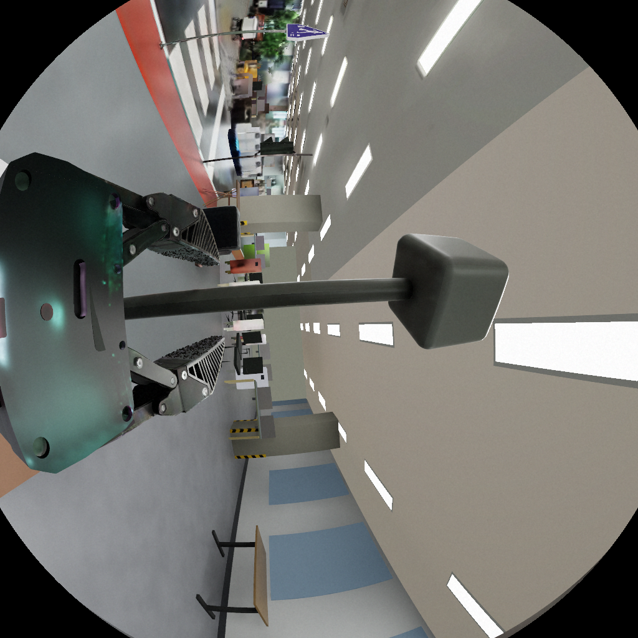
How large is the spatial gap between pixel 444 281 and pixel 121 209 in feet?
0.587

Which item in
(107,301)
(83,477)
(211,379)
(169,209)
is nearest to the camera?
(107,301)

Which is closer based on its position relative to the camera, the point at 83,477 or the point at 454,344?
the point at 454,344

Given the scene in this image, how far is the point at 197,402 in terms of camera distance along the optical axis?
130mm

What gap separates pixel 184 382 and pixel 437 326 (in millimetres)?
171

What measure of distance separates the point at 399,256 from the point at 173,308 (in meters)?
0.186

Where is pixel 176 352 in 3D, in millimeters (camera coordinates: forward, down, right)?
(144, 22, -91)

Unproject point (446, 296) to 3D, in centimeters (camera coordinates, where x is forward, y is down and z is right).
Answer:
(16.2, -1.6, 8.9)

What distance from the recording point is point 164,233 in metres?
0.104

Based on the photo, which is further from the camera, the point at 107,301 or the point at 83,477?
the point at 83,477

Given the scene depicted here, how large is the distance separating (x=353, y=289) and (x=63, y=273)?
16.9 cm

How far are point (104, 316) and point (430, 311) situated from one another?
0.609 ft

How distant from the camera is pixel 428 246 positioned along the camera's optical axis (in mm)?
176

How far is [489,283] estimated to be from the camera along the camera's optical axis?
0.535 feet

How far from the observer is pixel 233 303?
17.0cm

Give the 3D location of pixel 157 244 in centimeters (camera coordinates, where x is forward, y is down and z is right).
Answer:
(11.4, -4.0, -8.6)

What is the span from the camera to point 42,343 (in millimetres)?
35

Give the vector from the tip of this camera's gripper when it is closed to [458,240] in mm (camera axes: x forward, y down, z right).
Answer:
(8, -57, 209)

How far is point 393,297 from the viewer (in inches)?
7.56

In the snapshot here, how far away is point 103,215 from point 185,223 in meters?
0.073

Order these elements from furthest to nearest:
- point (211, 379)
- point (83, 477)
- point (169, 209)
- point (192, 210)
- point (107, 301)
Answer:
point (83, 477) → point (211, 379) → point (192, 210) → point (169, 209) → point (107, 301)

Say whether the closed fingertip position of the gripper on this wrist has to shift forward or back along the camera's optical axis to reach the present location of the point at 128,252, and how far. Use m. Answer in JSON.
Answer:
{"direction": "back", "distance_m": 0.115}

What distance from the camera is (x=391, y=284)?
0.189 meters

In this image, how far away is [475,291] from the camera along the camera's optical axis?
16.4 cm

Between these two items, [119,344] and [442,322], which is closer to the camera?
[119,344]

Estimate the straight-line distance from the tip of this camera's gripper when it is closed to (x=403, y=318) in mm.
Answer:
155

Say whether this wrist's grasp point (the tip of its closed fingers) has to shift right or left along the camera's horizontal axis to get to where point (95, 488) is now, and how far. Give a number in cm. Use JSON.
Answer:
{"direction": "left", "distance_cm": 140.3}
